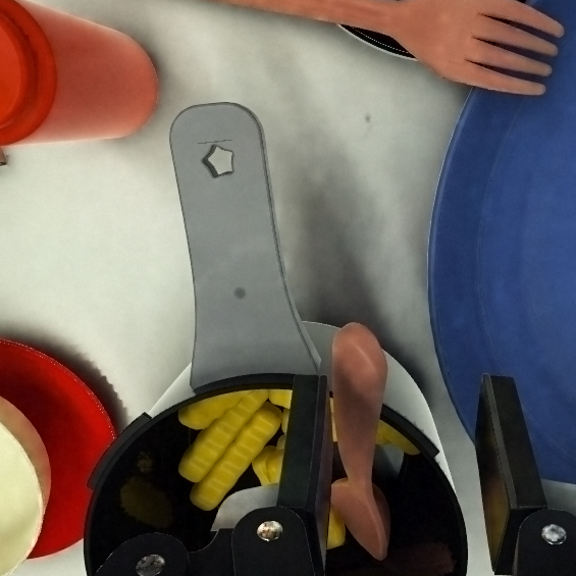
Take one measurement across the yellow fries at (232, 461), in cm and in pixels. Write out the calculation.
True size ≈ 5.1 cm
Edges: (196, 505), (278, 408)
Size in the image = √((278 − 196)² + (505 − 408)²) = 127 px
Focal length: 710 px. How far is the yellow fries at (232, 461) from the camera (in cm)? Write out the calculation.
Distance from the camera = focal length × true size ÷ size in the image = 710 × 5.1 ÷ 127 = 28.5 cm
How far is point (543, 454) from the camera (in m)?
0.278
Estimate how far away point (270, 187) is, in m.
0.191
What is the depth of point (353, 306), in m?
0.273
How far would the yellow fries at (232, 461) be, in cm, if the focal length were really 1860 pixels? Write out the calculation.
Distance from the camera = focal length × true size ÷ size in the image = 1860 × 5.1 ÷ 127 = 74.7 cm
